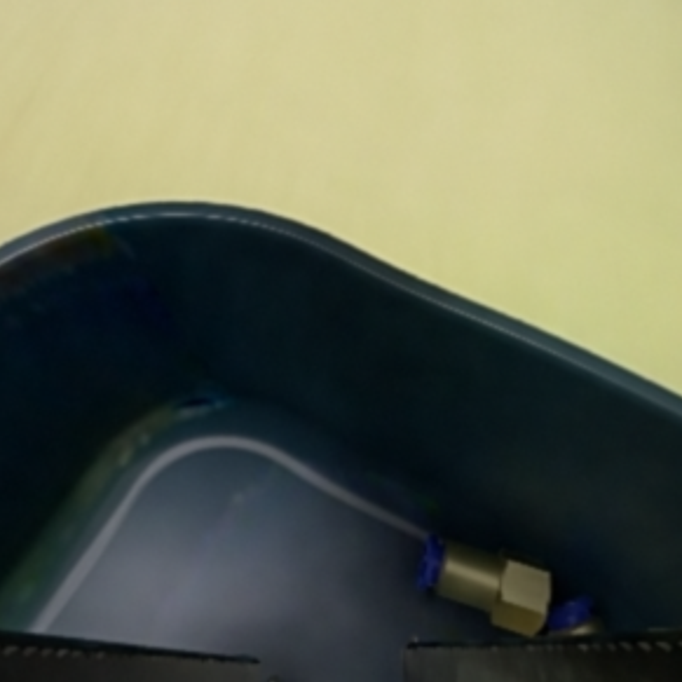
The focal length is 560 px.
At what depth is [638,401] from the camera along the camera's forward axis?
0.279 feet

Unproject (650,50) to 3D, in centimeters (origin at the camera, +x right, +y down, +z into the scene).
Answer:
(12.8, -12.0, 23.7)

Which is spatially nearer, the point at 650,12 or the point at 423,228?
the point at 423,228

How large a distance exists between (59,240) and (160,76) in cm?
14.7

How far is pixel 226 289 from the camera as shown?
0.11 metres

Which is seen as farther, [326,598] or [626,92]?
[626,92]

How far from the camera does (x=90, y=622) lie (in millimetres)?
123

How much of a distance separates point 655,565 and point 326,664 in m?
0.07

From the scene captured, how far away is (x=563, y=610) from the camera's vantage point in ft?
0.39

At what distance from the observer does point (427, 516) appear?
137 millimetres

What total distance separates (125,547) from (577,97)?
0.724 feet

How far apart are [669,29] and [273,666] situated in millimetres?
285

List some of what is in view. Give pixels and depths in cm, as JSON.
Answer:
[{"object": "pipe connector", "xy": [528, 591], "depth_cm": 11.8}]

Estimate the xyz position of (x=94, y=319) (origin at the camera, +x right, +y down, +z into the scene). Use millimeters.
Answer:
(-47, -4, 107)

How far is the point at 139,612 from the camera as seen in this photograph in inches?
4.90

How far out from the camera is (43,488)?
118mm

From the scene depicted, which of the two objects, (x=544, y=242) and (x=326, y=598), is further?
(x=544, y=242)

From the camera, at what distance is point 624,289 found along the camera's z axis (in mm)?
179
